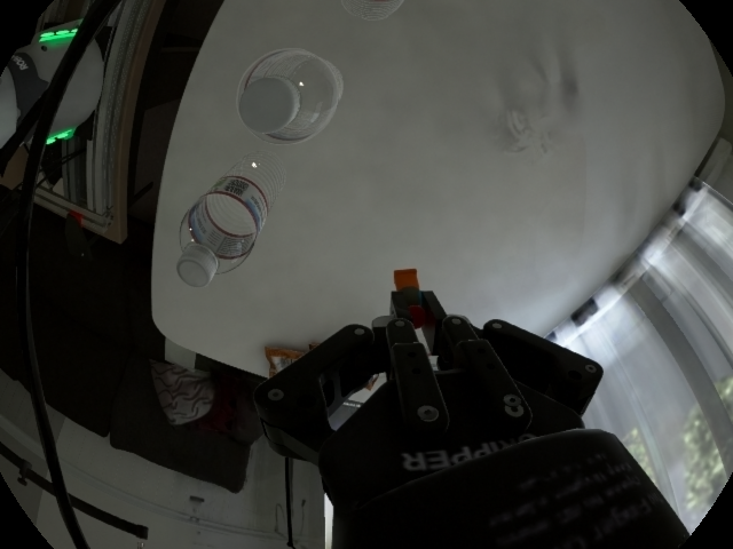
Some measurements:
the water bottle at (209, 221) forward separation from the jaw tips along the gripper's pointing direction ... 3.0 cm
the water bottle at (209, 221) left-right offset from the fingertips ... left: 13.6 cm
